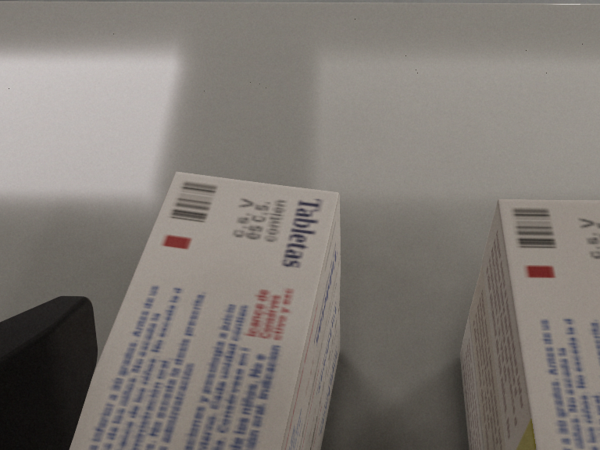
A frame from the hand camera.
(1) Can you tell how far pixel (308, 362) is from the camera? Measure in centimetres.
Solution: 17.7 centimetres.
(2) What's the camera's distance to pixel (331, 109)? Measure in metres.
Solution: 0.327 metres.
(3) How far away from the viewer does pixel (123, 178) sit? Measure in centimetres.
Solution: 30.7 centimetres.
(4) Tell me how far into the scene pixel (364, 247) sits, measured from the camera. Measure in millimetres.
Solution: 281 millimetres.
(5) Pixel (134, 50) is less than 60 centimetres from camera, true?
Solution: Yep.
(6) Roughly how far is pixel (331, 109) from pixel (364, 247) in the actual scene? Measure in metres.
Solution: 0.073 metres.
